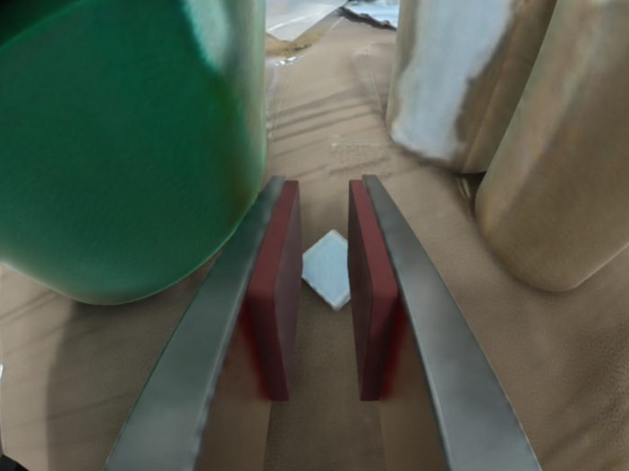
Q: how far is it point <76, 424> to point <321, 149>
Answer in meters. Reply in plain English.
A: The distance from point <76, 424> to point <321, 149> is 0.147 m.
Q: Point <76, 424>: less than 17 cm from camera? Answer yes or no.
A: yes
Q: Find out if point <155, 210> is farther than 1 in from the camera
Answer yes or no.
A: yes
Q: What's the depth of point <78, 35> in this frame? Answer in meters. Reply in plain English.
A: From the lens, point <78, 35> is about 0.033 m away.
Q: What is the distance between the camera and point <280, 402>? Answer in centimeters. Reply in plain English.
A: The z-distance from the camera to point <280, 402> is 8.4 cm.
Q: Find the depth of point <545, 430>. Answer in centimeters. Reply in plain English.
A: The estimated depth of point <545, 430> from the camera is 7.1 cm.
